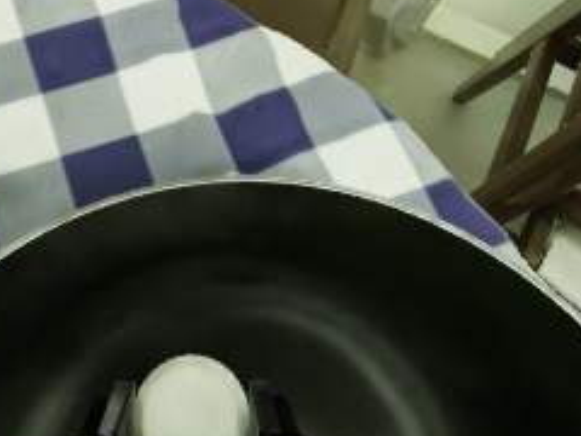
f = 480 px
### From the camera's point of view, is the white container located at (x=177, y=405) or point (x=342, y=299) farther away?
point (x=342, y=299)

### whether point (x=185, y=59) is farther from the viewer than point (x=364, y=71)
(Y/N)
N

### Which one is more in the foreground, point (x=250, y=313) or point (x=441, y=245)?
point (x=441, y=245)

### How far does point (x=85, y=357) lie from the point of view of this shot, in inches? Roughly is fine. Number only.
8

### Measure the straight-line distance from point (x=85, y=357) to the white container located at (x=177, y=405). Answer in inches. Roughly is fine. Number only.
4

### How far is point (x=250, y=204) from me, looking through this camera, in inches? Roughly is fine. Number only.
7

